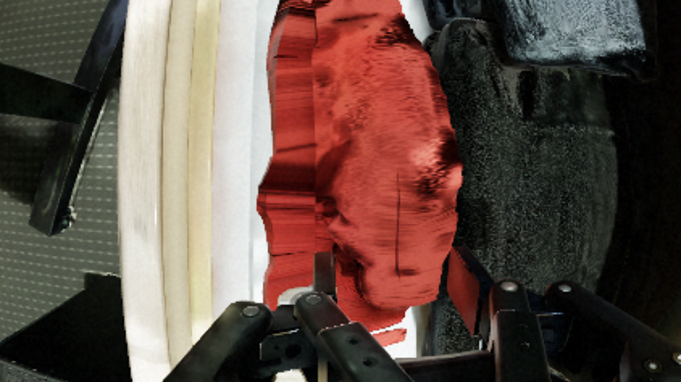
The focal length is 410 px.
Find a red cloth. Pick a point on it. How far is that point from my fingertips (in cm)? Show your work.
Where the fingertips would meet: pixel (390, 264), depth: about 17.0 cm
Red cloth: pixel (359, 116), depth: about 24.5 cm
Ahead = object depth - fingertip depth = 24.5 - 17.0 = 7.5 cm
Right of the fingertips: about -0.4 cm
Down from the fingertips: about -7.6 cm
Distance = sqrt(ahead^2 + right^2 + down^2) = sqrt(7.5^2 + (-0.4)^2 + (-7.6)^2) = 10.7 cm
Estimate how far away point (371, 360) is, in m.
0.085
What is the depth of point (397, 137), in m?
0.238
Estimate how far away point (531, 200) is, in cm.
24.5
